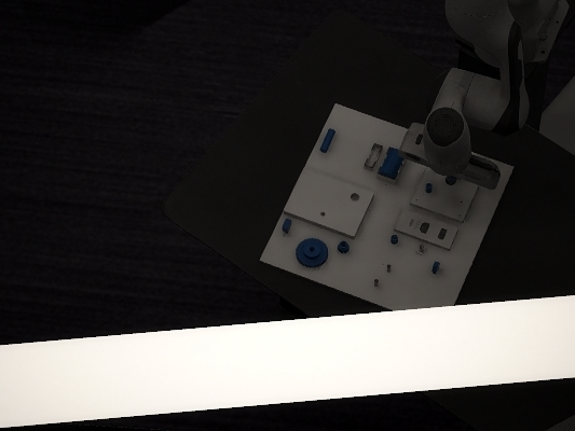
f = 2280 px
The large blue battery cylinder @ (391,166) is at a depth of 4.48m.
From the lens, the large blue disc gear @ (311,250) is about 4.43m away.
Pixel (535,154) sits 4.54m from the camera.
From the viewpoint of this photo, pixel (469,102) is 4.22m away.
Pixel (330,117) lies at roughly 4.58m from the camera.
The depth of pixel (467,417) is 4.28m.
